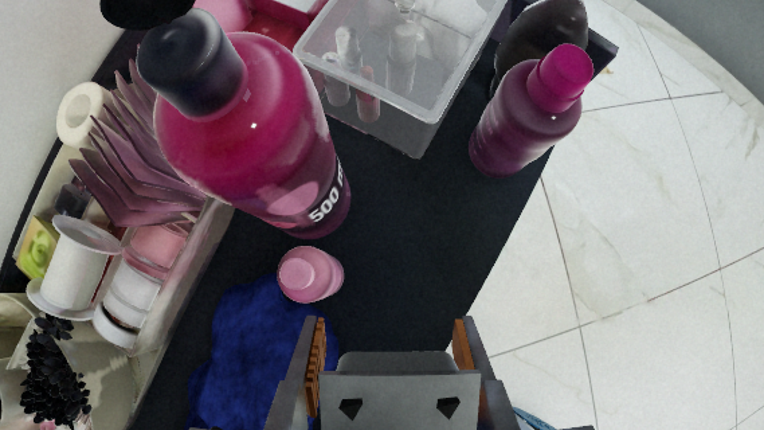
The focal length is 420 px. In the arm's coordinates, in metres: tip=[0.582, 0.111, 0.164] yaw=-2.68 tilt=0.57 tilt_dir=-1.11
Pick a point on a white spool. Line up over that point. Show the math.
White spool: at (81, 262)
Going straight down, the gripper lands at: (385, 305)
Error right in the image ≈ -0.212 m
Error up in the image ≈ 0.030 m
Image right, in the arm's axes = (cos(yaw), sin(yaw)) = (cos(-2.68), sin(-2.68)) = (-0.895, -0.445)
Image up, in the arm's axes = (-sin(yaw), cos(yaw)) = (0.445, -0.895)
Move = error right · image right + error up · image up = -0.212 · (-0.895, -0.445) + 0.030 · (0.445, -0.895) = (0.203, 0.067) m
New position = tip + move = (0.582, 0.111) + (0.203, 0.067) = (0.785, 0.178) m
Length of the move = √(0.203² + 0.067²) = 0.214 m
Lined up to begin with (within 0.02 m)? 0.214 ≥ 0.02, so no
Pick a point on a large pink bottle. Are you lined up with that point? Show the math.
Large pink bottle: at (254, 172)
Going straight down, the gripper lands at: (385, 305)
Error right in the image ≈ -0.046 m
Error up in the image ≈ 0.058 m
Image right, in the arm's axes = (cos(yaw), sin(yaw)) = (cos(-2.68), sin(-2.68)) = (-0.895, -0.445)
Image up, in the arm's axes = (-sin(yaw), cos(yaw)) = (0.445, -0.895)
Move = error right · image right + error up · image up = -0.046 · (-0.895, -0.445) + 0.058 · (0.445, -0.895) = (0.067, -0.031) m
New position = tip + move = (0.582, 0.111) + (0.067, -0.031) = (0.649, 0.080) m
Length of the move = √(0.067² + (-0.031)²) = 0.074 m
Lined up (within 0.02 m)? 0.074 ≥ 0.02, so no
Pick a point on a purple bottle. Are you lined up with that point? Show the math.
Purple bottle: at (501, 153)
Going straight down, the gripper lands at: (385, 305)
Error right in the image ≈ 0.079 m
Error up in the image ≈ 0.105 m
Image right, in the arm's axes = (cos(yaw), sin(yaw)) = (cos(-2.68), sin(-2.68)) = (-0.895, -0.445)
Image up, in the arm's axes = (-sin(yaw), cos(yaw)) = (0.445, -0.895)
Move = error right · image right + error up · image up = 0.079 · (-0.895, -0.445) + 0.105 · (0.445, -0.895) = (-0.024, -0.129) m
New position = tip + move = (0.582, 0.111) + (-0.024, -0.129) = (0.558, -0.018) m
Length of the move = √((-0.024)² + (-0.129)²) = 0.131 m
Lined up (within 0.02 m)? 0.131 ≥ 0.02, so no
